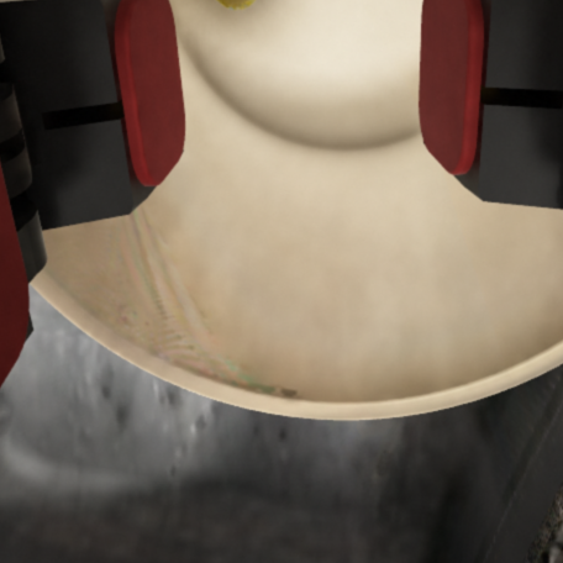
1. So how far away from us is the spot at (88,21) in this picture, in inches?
4.6 inches
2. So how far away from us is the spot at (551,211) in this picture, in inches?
8.3 inches
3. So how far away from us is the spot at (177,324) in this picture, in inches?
8.0 inches
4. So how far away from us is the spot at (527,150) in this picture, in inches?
4.8 inches
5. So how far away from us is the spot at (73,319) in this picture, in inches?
7.3 inches
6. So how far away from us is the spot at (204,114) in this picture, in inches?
11.8 inches
